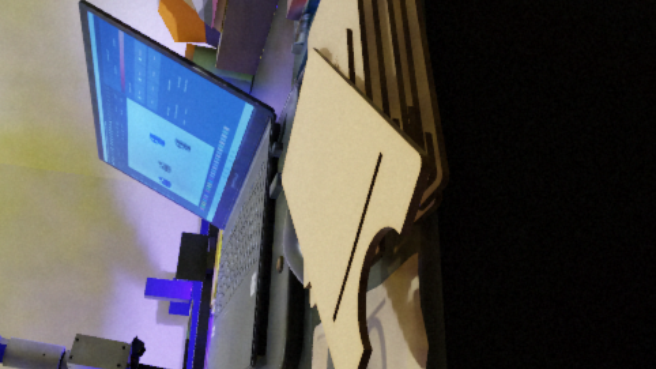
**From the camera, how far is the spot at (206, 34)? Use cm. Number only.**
96.4

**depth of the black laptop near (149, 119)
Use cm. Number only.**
66.0

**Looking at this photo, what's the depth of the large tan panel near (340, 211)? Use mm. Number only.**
219

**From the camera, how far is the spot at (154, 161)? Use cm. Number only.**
75.3

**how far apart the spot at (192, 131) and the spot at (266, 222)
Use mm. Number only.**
201

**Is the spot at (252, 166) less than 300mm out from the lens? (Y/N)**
N.

